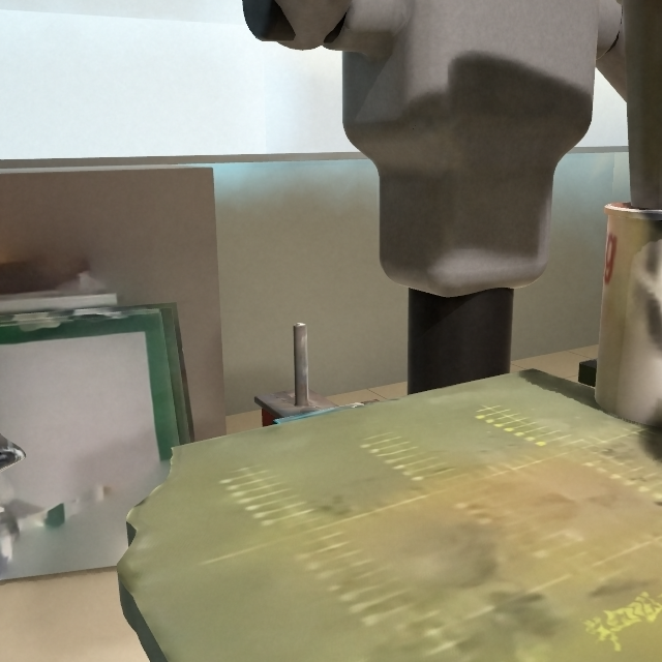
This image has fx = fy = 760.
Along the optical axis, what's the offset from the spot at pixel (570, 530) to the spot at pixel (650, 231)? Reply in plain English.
The additional distance from the camera to the spot at pixel (650, 231), beyond the spot at pixel (570, 530), is 11 cm.
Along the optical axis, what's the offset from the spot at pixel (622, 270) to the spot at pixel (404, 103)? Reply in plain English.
The additional distance from the camera to the spot at pixel (404, 103), beyond the spot at pixel (622, 270), is 27 cm.
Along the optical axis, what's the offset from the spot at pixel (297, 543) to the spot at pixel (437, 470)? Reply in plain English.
The additional distance from the camera to the spot at pixel (437, 470), beyond the spot at pixel (297, 543), is 8 cm.
